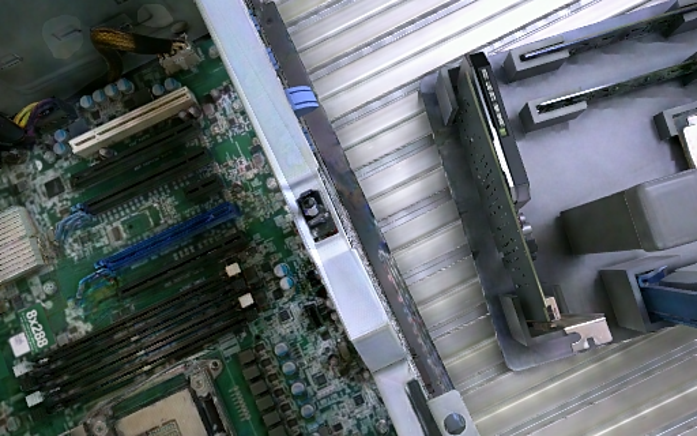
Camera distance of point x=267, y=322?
Close to 36.4 cm.
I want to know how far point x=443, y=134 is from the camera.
Somewhere near 38.6 cm.
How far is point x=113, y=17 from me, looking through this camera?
About 33.5 cm.
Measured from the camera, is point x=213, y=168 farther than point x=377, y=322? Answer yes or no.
Yes.
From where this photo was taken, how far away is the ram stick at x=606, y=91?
Somewhere near 35.9 cm.
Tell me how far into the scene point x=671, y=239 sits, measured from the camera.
I'd say 23.6 cm.
